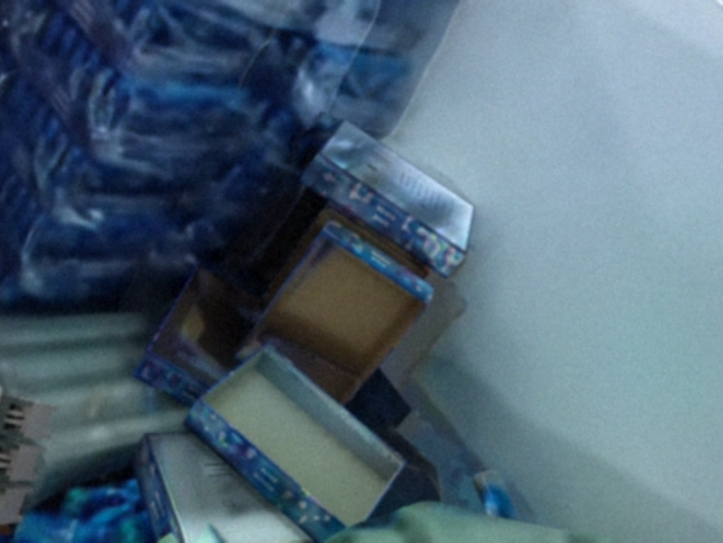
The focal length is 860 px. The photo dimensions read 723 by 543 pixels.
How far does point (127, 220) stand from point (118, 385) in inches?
6.10

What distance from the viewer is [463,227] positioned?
2.717ft

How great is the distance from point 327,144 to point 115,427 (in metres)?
0.320

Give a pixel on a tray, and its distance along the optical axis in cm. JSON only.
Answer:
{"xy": [446, 227], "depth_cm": 80.6}

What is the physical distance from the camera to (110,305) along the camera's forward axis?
866 millimetres

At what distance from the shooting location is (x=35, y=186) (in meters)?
0.748

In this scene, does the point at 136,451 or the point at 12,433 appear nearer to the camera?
the point at 12,433

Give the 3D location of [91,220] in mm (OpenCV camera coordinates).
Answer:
(-245, -46, 774)

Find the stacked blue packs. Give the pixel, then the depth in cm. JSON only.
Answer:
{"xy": [249, 156], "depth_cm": 85.0}

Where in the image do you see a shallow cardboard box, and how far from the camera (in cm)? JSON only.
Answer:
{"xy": [181, 489], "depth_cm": 65.0}

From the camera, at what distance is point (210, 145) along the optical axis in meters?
0.804

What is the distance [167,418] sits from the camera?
2.620ft

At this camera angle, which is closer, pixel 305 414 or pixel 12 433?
pixel 12 433

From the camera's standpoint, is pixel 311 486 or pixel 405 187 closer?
pixel 311 486

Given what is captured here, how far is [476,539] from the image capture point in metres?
0.675

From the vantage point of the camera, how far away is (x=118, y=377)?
0.807m

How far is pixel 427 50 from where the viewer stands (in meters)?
0.901

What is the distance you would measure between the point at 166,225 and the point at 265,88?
0.167 meters

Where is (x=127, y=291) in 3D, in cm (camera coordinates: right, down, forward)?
(-23.7, 2.1, 86.7)

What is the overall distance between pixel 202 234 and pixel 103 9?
27.2cm
